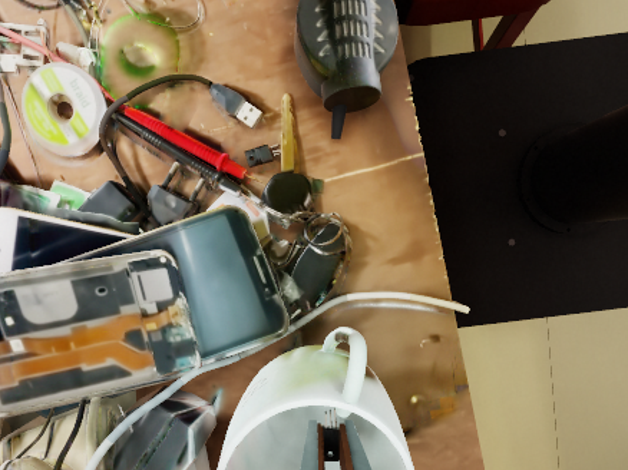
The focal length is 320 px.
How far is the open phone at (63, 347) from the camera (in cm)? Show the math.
Real size ≈ 7.8 cm
Opposite edges: (46, 266), (75, 402)
Size in the image = √((75 − 46)² + (402 − 266)²) = 139 px
Depth = focal length × real size / size in the image = 320 × 7.8 / 139 = 18.0 cm
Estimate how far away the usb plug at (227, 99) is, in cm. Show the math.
Real size ≈ 3.6 cm
Opposite edges: (210, 87), (257, 122)
Size in the image = √((257 − 210)² + (122 − 87)²) = 59 px
Depth = focal length × real size / size in the image = 320 × 3.6 / 59 = 19.5 cm
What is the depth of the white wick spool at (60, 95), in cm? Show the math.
Real size ≈ 5.2 cm
Opposite edges: (28, 130), (84, 70)
Size in the image = √((84 − 28)² + (130 − 70)²) = 82 px
Depth = focal length × real size / size in the image = 320 × 5.2 / 82 = 20.3 cm
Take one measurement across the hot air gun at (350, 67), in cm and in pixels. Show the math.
Real size ≈ 5.1 cm
Opposite edges: (300, 67), (385, 67)
Size in the image = 385 − 300 = 85 px
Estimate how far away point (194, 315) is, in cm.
19.3
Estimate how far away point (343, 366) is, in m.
0.17
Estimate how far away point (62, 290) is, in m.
0.17
